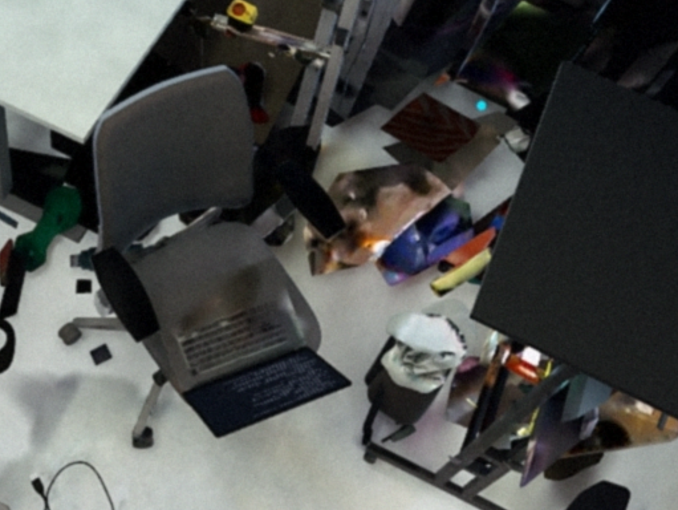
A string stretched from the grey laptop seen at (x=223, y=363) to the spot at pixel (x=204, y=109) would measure 63 centimetres.
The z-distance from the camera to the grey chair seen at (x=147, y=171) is 232 centimetres.
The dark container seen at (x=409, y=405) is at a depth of 291 centimetres.
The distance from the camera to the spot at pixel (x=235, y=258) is 262 centimetres.
